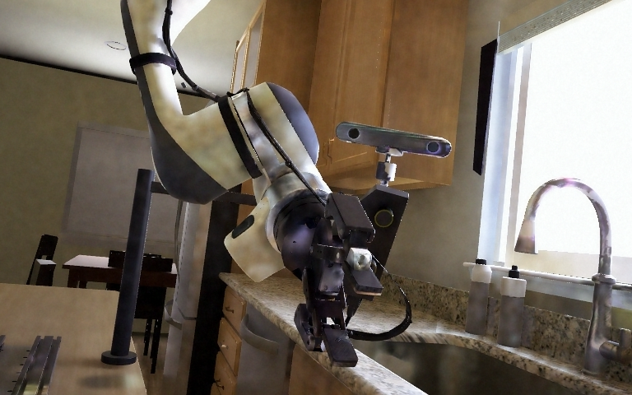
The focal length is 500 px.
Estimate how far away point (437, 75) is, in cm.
178.0
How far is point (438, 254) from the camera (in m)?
1.80
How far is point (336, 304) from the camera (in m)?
0.45
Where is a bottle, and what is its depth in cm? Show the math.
Position in the image: (508, 334)
Edge pixels: (507, 347), (515, 265)
Span in the image = sqrt((515 - 507)**2 + (347 - 265)**2) = 82 px
Actual span ~ 21.4 cm
Distance = focal length * actual span / span in the image = 500 * 21.4 / 82 = 130.5 cm
